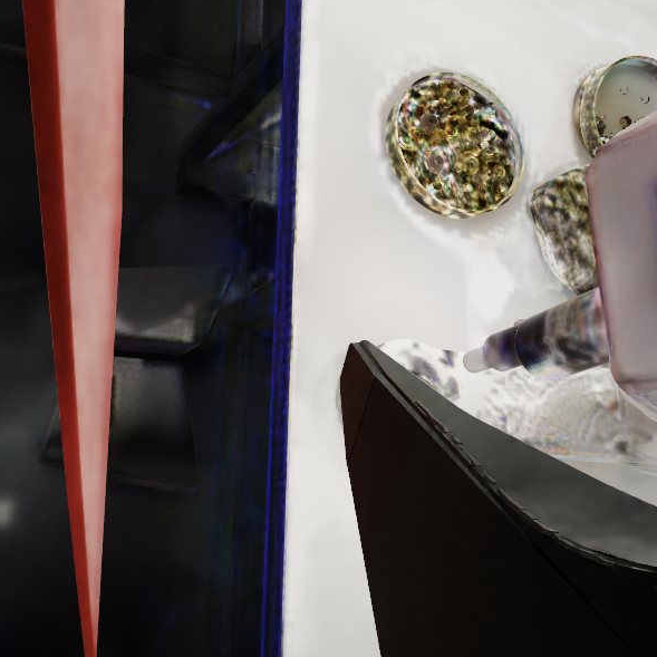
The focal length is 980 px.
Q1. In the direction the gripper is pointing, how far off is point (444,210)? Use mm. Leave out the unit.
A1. 295

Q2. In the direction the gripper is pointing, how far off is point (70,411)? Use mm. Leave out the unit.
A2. 24

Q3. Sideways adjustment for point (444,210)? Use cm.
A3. right: 14.0

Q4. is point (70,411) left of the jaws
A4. Yes.

